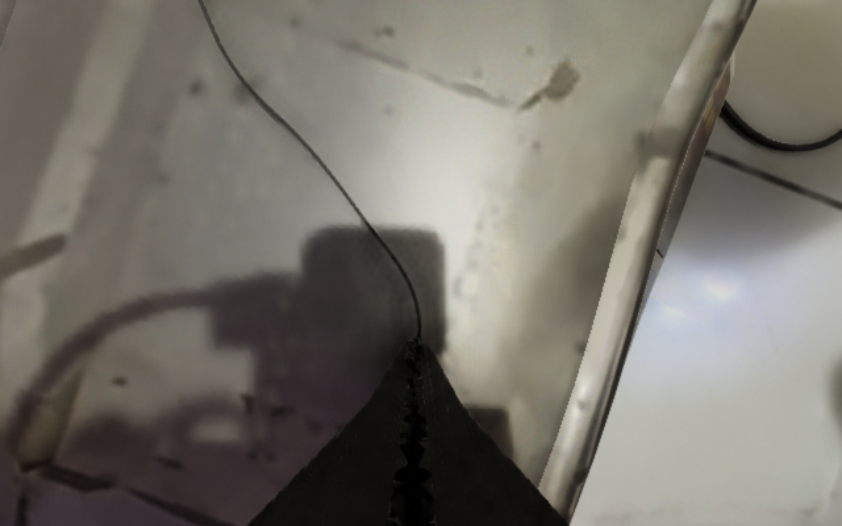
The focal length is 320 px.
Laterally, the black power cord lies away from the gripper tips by 29.3 cm to the right.
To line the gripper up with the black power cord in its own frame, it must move 3.9 cm up.
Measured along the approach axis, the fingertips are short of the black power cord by 17.4 cm.
